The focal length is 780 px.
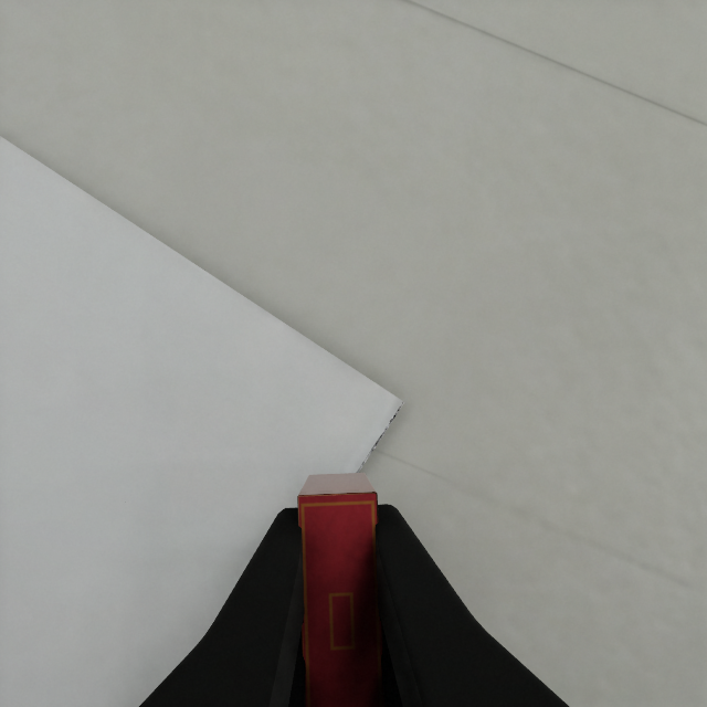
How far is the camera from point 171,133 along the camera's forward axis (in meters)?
0.165

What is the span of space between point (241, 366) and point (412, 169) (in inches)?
2.16

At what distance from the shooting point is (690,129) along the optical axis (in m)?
0.166

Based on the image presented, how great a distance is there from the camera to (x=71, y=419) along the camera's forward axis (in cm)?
16.0

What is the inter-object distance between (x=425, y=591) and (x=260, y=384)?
0.280ft

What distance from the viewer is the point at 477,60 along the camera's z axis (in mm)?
166

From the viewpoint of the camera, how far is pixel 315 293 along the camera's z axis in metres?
0.164

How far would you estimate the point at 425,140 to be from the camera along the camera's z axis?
0.543ft

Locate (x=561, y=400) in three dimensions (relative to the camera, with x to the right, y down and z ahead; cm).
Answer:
(4.4, 1.0, 16.4)

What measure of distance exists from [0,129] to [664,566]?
0.547 feet

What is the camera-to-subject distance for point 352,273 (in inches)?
6.48

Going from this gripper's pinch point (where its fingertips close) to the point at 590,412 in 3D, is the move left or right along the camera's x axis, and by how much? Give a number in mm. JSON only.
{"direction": "right", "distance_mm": 52}

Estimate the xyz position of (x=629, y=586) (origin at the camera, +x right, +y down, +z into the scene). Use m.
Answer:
(0.057, 0.048, 0.163)

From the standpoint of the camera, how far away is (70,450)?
16.0 centimetres

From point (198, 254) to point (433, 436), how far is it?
62 millimetres

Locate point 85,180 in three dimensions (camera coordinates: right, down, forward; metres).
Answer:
(-0.056, -0.036, 0.165)

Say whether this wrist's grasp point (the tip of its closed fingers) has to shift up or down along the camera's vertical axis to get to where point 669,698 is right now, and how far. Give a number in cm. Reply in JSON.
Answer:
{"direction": "down", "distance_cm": 4.5}

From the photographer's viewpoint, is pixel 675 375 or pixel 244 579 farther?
pixel 675 375

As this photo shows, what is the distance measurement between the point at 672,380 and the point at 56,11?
15.2 centimetres

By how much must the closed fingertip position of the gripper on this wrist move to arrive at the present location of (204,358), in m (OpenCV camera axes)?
(-0.028, -0.025, 0.049)

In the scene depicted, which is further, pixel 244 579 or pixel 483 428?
pixel 483 428

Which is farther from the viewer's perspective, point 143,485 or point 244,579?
point 143,485

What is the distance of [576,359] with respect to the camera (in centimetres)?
16.4

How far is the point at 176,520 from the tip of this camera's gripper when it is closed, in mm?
59

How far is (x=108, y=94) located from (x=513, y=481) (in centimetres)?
11.8
